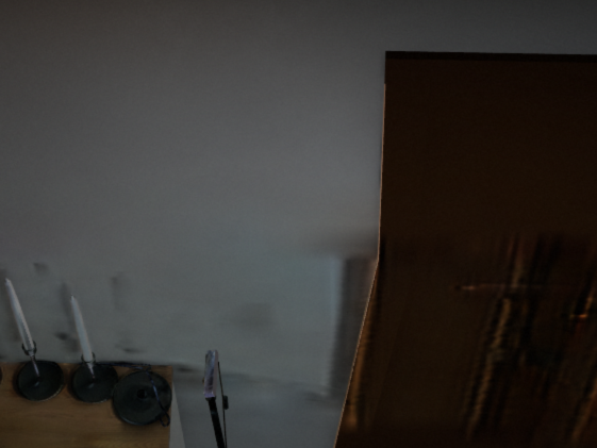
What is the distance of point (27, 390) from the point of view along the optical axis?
4506 mm

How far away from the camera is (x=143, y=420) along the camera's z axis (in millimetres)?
4446

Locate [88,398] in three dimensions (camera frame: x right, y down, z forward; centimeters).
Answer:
(-51.5, 42.9, 449.2)

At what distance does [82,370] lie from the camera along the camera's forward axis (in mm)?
4529

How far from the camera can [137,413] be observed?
14.614 feet

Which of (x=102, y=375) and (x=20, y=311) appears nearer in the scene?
(x=20, y=311)

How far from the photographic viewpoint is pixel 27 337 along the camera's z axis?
4.294 m

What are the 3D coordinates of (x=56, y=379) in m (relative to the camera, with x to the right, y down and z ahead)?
(-0.597, 0.384, 4.519)

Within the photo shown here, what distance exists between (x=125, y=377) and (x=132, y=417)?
0.365 ft

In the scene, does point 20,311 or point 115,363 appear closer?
point 20,311

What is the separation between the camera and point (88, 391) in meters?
4.501

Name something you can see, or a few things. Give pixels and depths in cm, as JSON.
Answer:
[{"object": "black candle holder", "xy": [95, 378], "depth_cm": 449.0}, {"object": "white candle", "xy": [82, 341], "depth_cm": 428.4}]

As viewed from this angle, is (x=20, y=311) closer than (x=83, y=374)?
Yes

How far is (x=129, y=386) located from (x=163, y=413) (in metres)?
0.111

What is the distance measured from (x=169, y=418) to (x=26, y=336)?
0.411m

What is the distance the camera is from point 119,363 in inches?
178.26

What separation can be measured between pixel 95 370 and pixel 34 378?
15.0cm

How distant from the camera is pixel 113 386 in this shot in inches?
177.41
